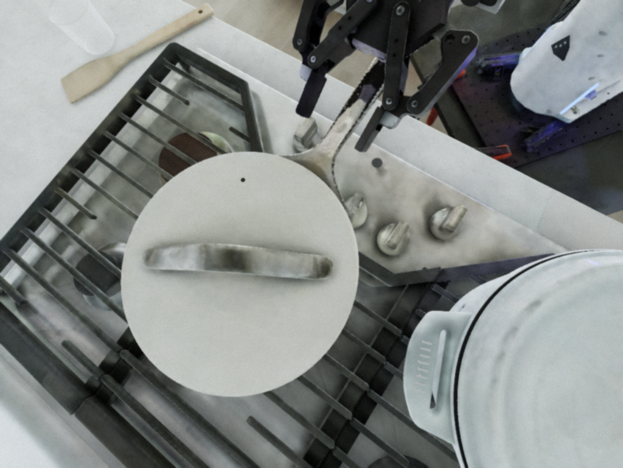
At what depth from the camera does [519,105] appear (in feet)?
1.989

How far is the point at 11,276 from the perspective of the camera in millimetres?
419

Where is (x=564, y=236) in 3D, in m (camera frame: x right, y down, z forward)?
(0.334, 0.004, 0.364)

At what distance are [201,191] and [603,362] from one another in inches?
12.94

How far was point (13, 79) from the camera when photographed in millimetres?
508

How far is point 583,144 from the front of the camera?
0.584 metres

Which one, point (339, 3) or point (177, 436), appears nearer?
point (339, 3)

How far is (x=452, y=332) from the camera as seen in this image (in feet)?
0.704

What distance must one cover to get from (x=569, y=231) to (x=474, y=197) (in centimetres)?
12.5

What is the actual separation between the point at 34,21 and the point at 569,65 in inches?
38.99

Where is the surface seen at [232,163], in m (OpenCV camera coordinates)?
(-0.072, -0.063, 0.250)

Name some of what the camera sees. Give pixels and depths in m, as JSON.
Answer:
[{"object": "lid", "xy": [197, 256], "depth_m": 0.205}, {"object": "hob knob", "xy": [394, 239], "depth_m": 0.334}, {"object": "dutch oven", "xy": [425, 351], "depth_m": 0.213}, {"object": "stove grate", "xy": [62, 387], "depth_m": 0.336}, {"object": "wooden utensil", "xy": [93, 75], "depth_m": 0.486}, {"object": "clear cup", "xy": [98, 36], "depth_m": 0.475}]

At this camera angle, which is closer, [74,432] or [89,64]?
[74,432]

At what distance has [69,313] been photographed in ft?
1.374

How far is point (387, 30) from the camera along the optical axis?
0.681 feet

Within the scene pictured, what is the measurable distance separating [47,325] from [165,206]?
338 millimetres

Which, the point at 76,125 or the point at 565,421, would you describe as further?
the point at 76,125

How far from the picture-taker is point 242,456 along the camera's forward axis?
0.304 m
